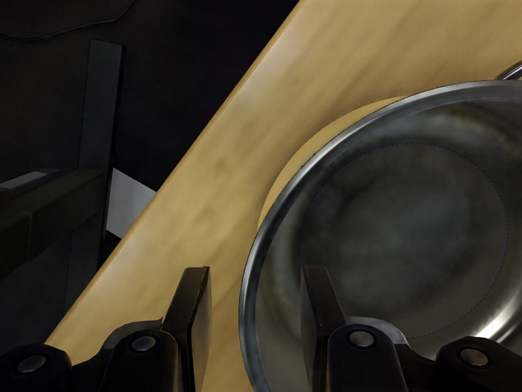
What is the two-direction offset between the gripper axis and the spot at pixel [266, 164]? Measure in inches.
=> right: 0.1 inches, up: 1.2 inches
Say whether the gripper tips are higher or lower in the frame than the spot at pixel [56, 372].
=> higher
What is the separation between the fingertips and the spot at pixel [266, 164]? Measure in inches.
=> around 2.0 inches
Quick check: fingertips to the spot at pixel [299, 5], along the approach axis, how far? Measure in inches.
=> around 1.6 inches
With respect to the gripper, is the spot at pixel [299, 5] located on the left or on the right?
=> right
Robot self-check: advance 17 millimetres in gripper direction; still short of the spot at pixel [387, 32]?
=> yes
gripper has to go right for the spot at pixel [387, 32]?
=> yes
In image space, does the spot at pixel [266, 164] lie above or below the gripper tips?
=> above
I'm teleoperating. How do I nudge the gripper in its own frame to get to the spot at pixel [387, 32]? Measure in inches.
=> right: 1.8 inches, up: 3.0 inches, forward: 1.6 inches
